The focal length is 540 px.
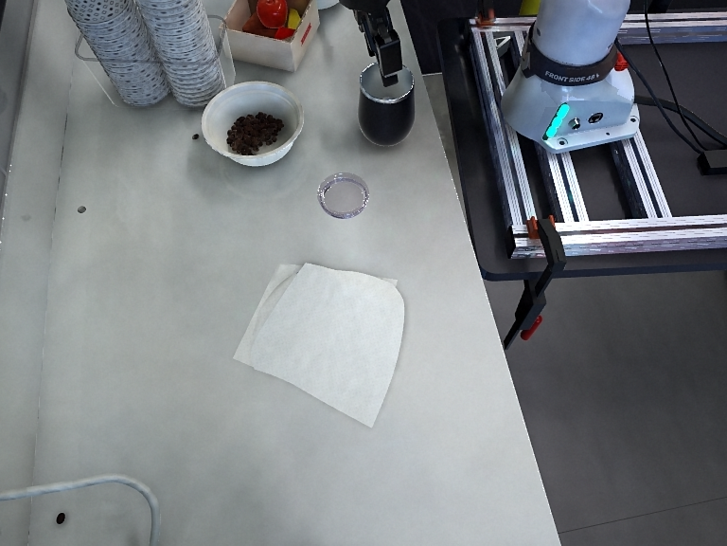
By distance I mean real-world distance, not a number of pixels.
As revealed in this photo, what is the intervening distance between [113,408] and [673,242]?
31.95 inches

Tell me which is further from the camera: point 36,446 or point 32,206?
point 32,206

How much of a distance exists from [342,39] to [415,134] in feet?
0.829

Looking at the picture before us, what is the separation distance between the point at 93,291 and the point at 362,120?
452mm

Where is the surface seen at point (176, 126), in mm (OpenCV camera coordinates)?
(-302, -237, 892)

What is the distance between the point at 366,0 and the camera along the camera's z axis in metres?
0.614

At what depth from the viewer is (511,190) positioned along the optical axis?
826 millimetres

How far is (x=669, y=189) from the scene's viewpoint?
869 mm

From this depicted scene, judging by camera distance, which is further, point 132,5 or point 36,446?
point 132,5

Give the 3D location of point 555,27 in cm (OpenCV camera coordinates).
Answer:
(25.3, -32.3, 70.1)

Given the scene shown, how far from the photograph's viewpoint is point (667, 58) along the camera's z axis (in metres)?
1.012

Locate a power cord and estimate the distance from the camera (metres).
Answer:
(76, 482), 0.544 metres

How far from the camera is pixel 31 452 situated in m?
0.657

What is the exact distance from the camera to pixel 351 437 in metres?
0.661

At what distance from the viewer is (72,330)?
734 millimetres

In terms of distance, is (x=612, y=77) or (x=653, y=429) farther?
(x=653, y=429)

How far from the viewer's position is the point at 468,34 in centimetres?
99.7

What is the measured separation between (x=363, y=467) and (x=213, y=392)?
21.1 cm
